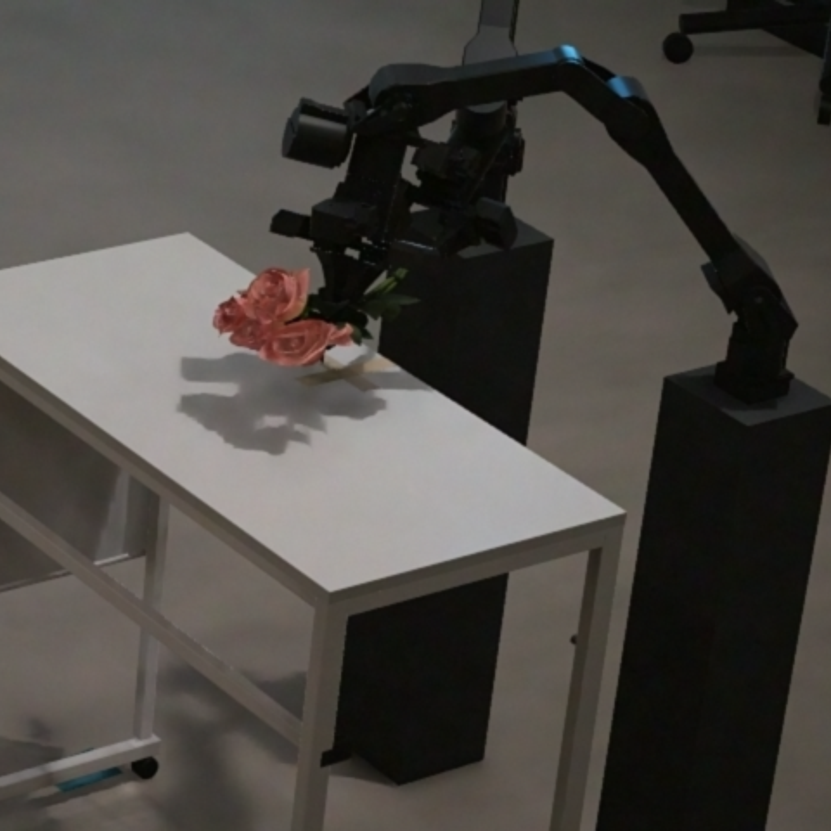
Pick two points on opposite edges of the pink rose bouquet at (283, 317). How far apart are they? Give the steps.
Real size ≈ 20.4 cm
Endpoints: (213, 317), (396, 317)
Size in the image = 396 − 213 = 183 px
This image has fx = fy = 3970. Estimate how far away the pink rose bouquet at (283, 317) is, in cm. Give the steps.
Depth = focal length × real size ÷ size in the image = 3970 × 20.4 ÷ 183 = 442.6 cm
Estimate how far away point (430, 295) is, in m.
4.812
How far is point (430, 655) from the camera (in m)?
4.994
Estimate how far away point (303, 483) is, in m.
4.159
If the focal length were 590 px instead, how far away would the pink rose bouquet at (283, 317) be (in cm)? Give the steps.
Depth = focal length × real size ÷ size in the image = 590 × 20.4 ÷ 183 = 65.8 cm
